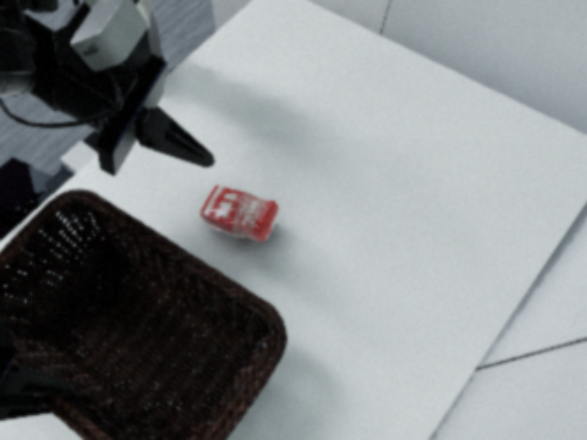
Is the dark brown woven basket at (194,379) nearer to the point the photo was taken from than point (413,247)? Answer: yes
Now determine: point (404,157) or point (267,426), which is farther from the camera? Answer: point (404,157)
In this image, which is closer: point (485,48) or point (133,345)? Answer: point (133,345)
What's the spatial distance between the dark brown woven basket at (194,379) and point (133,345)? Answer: approximately 85 mm
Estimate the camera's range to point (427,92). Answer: approximately 630 mm
